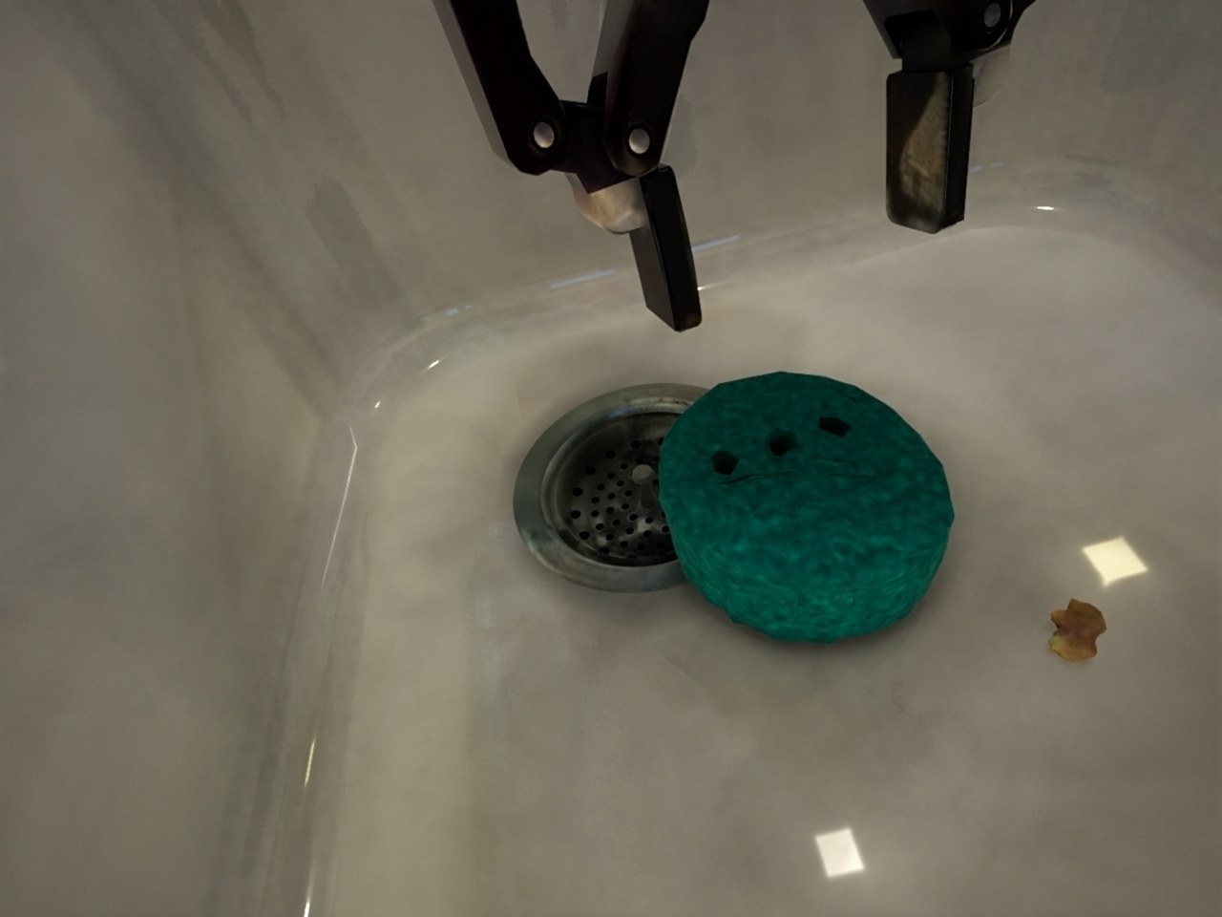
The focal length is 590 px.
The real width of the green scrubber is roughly 0.088 metres.
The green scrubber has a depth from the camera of 0.174 metres.
